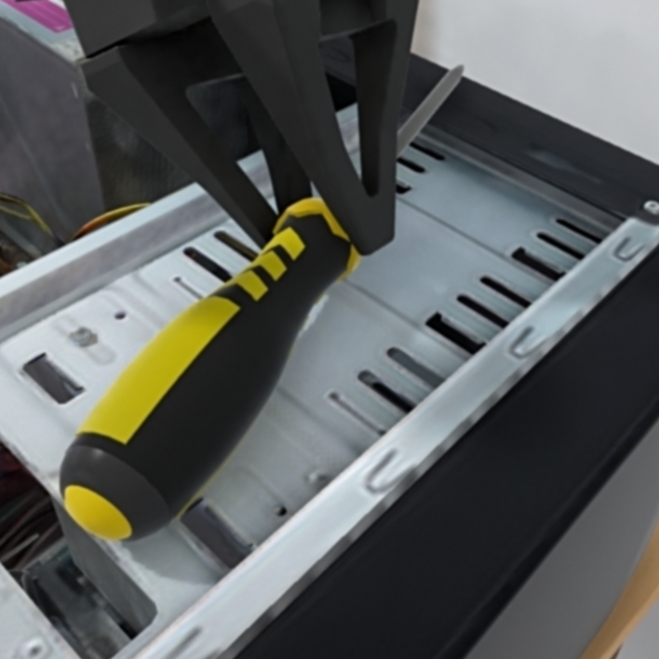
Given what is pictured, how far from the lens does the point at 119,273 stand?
0.832 ft

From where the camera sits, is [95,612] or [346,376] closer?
[346,376]

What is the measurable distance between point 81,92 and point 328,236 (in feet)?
0.61

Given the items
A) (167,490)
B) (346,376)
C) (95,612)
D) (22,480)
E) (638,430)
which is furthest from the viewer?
(22,480)

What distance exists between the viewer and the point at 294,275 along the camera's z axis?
21.3 cm

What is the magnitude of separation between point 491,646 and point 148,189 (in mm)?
293

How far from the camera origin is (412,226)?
270 mm

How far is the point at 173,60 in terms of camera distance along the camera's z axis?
0.723 feet

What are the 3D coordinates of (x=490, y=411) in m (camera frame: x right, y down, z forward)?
(0.039, 0.020, 0.200)

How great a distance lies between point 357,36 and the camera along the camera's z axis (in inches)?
8.95

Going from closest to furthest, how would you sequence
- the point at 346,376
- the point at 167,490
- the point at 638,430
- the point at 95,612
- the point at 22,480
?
the point at 167,490, the point at 638,430, the point at 346,376, the point at 95,612, the point at 22,480

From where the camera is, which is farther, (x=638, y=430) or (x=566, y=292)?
(x=566, y=292)

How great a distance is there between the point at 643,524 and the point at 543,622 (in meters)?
0.08

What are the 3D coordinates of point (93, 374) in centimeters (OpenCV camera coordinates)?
(-6.1, 1.1, 22.5)

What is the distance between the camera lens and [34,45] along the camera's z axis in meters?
0.36

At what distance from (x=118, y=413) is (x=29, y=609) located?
42 mm

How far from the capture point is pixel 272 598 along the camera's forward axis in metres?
0.17

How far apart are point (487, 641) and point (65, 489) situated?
9.1 cm

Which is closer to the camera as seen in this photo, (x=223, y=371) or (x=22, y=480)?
(x=223, y=371)

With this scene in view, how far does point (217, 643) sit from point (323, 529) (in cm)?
3.0

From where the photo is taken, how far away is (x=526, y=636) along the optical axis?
0.21m

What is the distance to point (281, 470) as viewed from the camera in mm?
203

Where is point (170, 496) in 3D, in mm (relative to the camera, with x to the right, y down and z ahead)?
(-32, 33, 177)
